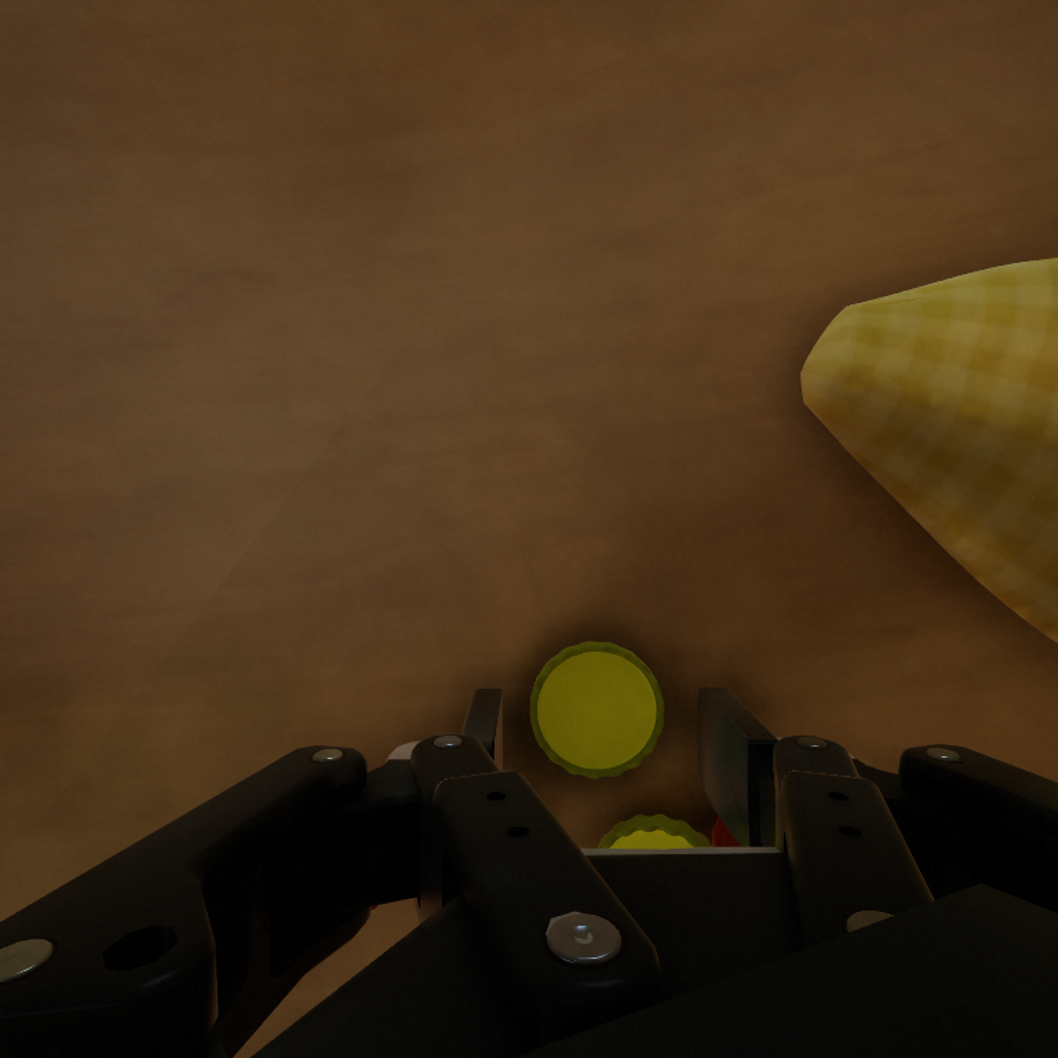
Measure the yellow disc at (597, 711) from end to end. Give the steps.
Physical span ≈ 3.2 cm
Opposite edges: (597, 641), (597, 778)
Span in the image = 778 − 641 = 137 px
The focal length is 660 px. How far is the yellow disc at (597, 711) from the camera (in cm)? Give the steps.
Distance = focal length × physical span / span in the image = 660 × 3.2 / 137 = 15.4 cm
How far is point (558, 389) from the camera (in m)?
0.16
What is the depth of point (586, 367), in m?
0.16
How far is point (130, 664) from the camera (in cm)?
16.3
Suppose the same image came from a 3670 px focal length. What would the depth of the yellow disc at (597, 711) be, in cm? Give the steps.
Distance = focal length × physical span / span in the image = 3670 × 3.2 / 137 = 85.7 cm
